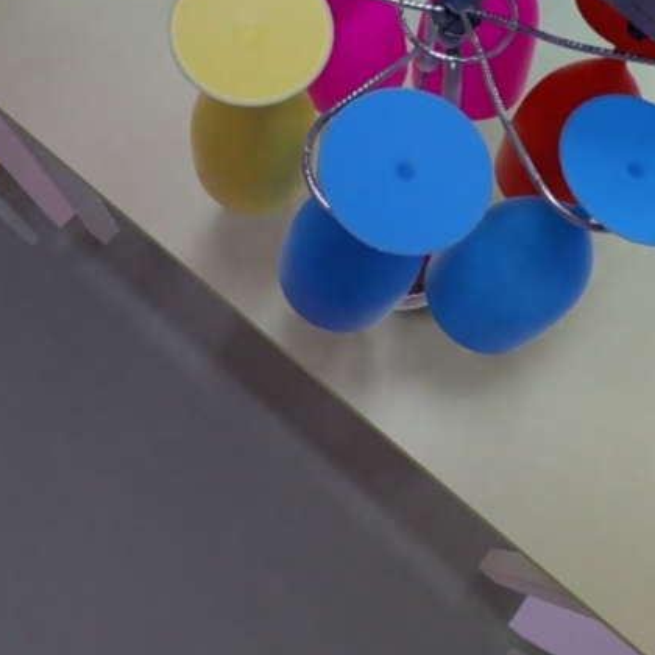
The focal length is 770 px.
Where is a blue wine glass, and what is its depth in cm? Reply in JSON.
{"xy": [418, 181], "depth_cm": 32.4}
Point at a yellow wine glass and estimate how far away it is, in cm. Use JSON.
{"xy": [223, 14], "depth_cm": 35.3}
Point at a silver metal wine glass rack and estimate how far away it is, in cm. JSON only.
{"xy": [426, 58], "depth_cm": 46.2}
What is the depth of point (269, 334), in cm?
63.6
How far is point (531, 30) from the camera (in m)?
0.36
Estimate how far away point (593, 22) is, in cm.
36.1
